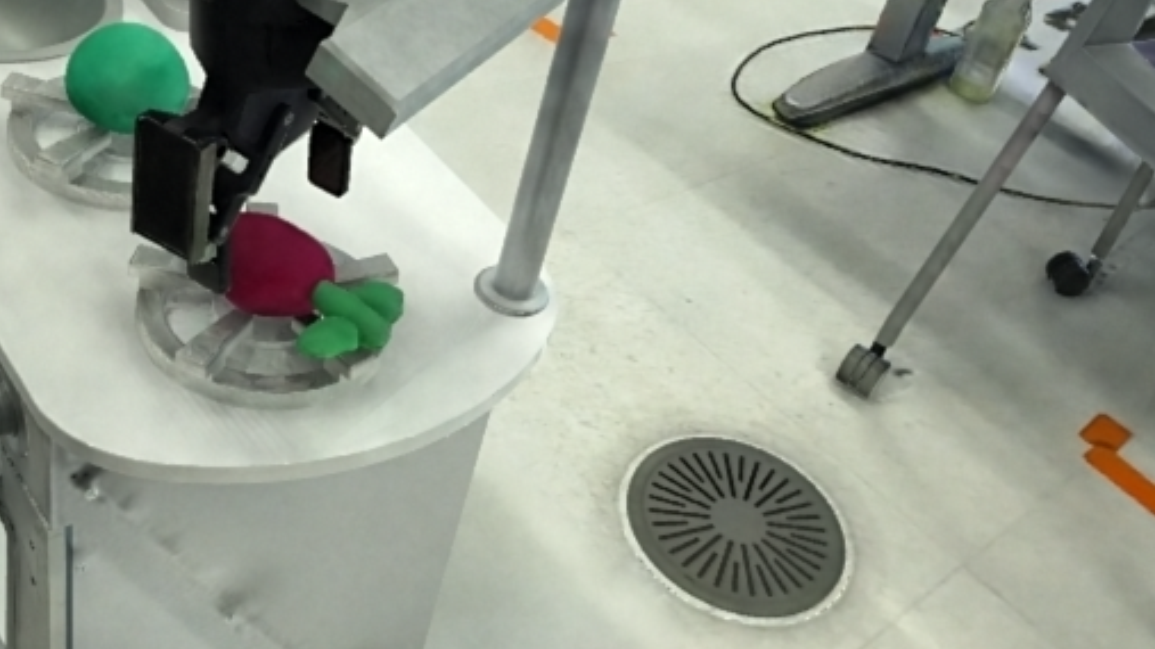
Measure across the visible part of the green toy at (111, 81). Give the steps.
Actual size ≈ 6.7 cm
Edges: (68, 100), (180, 52)
Size in the image = √((180 - 68)² + (100 - 52)²) = 122 px
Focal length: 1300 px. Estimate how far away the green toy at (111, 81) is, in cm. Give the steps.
Distance from the camera = focal length · actual size / size in the image = 1300 · 6.7 / 122 = 71.4 cm
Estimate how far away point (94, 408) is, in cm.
61.5
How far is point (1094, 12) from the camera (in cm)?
124.2
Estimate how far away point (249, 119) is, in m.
0.551
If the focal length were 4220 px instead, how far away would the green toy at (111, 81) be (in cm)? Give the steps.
Distance from the camera = focal length · actual size / size in the image = 4220 · 6.7 / 122 = 231.8 cm
